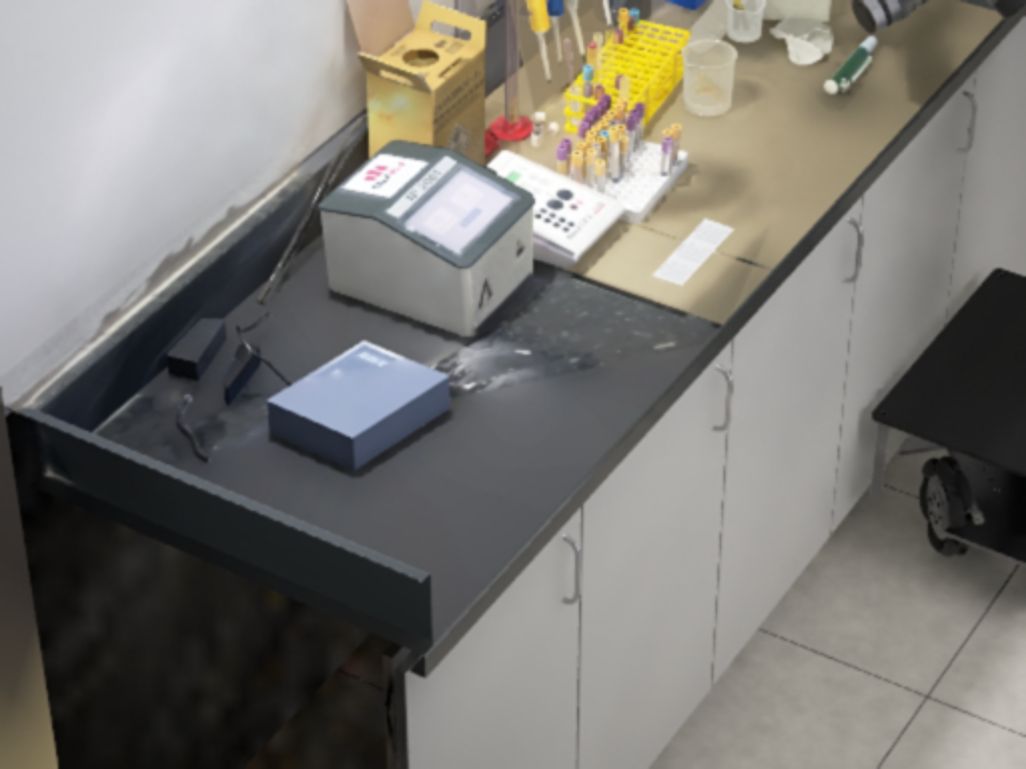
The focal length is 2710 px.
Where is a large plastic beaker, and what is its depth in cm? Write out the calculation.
Location: (708, 97)
Opposite edges: (709, 38), (709, 115)
Size in the image = 115 - 38 = 77 px
True size ≈ 12.1 cm
Depth = focal length × true size / size in the image = 2710 × 12.1 / 77 = 425.9 cm
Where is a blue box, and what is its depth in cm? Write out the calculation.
Location: (347, 395)
Opposite edges: (295, 444), (424, 365)
Size in the image = √((424 - 295)² + (444 - 365)²) = 151 px
True size ≈ 20.2 cm
Depth = focal length × true size / size in the image = 2710 × 20.2 / 151 = 362.5 cm
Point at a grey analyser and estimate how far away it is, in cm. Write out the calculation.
Location: (455, 245)
Opposite edges: (324, 196), (532, 269)
Size in the image = √((532 - 324)² + (269 - 196)²) = 220 px
True size ≈ 31.1 cm
Depth = focal length × true size / size in the image = 2710 × 31.1 / 220 = 383.1 cm
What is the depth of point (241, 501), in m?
3.283
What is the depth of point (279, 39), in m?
3.697
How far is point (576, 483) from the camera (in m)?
3.481
